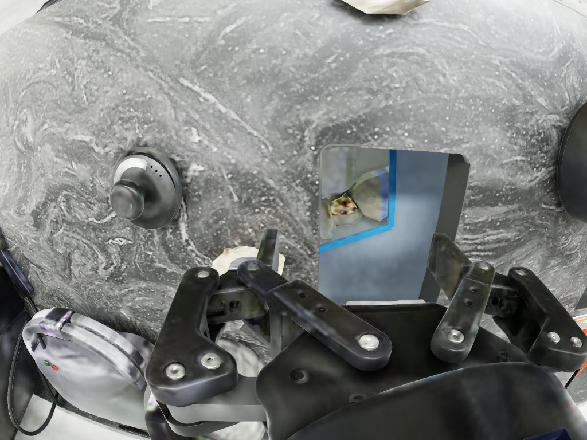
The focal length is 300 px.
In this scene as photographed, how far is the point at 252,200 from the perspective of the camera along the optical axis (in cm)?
27.7

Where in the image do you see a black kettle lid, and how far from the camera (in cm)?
[138,174], 25.0 cm

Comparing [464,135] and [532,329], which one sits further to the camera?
[464,135]

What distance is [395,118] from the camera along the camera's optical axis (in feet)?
0.779

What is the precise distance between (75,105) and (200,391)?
0.311 m

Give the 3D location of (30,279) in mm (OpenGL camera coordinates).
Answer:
(-431, -97, -355)

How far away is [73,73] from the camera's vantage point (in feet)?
0.735

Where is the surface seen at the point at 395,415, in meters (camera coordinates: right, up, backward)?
(0.015, -0.029, -0.036)

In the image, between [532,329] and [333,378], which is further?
[532,329]

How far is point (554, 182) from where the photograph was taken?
24.8cm

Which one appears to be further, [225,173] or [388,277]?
[388,277]

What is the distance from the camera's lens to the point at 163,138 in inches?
10.01

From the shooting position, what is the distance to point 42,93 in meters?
0.231

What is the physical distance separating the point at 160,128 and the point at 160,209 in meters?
0.076

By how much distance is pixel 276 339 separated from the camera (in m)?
0.100

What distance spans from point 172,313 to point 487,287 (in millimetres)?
108

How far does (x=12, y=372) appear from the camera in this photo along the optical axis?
0.315m

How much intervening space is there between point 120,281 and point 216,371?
1.099ft
